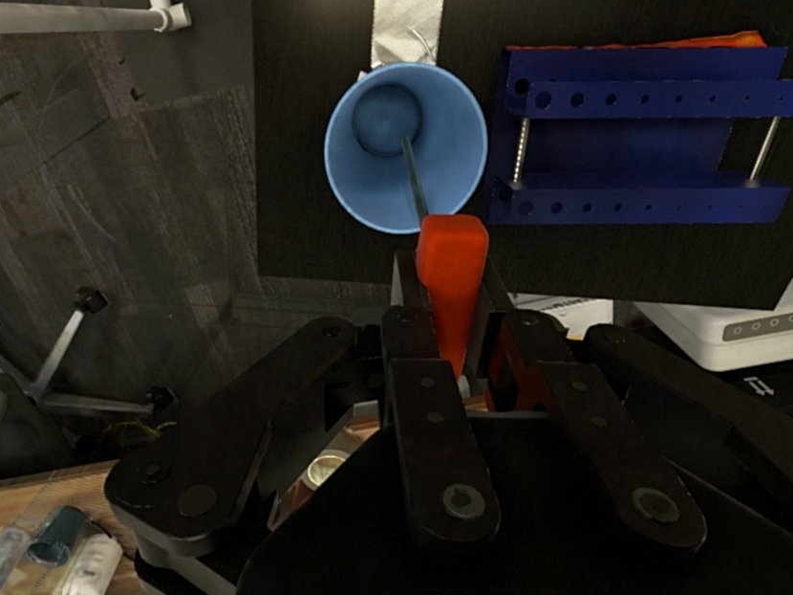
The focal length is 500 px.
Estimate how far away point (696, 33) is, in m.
0.365
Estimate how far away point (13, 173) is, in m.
1.338
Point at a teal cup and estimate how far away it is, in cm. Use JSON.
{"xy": [53, 546], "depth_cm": 98.7}
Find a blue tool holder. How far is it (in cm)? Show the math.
Position in the image: (592, 101)
Edge pixels: (656, 44), (657, 222)
Size in pixels = sqrt((657 - 656)^2 + (222 - 44)^2) = 178 px
Physical size ≈ 12.1 cm
Distance from the camera = focal length * physical size / size in pixels = 500 * 12.1 / 178 = 34.0 cm
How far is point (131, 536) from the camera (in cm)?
105.0
